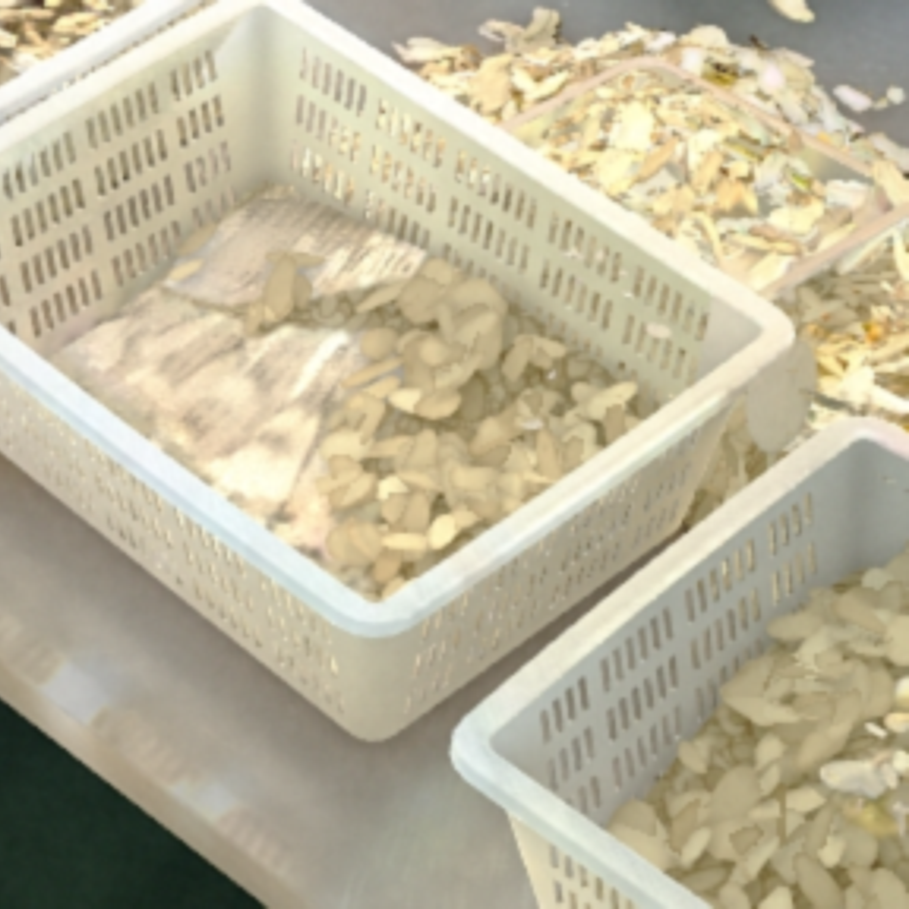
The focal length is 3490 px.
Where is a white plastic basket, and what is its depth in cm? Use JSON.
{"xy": [755, 339], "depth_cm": 233.0}
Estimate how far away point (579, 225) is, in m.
2.424
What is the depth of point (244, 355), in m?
2.567
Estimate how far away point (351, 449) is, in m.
2.482
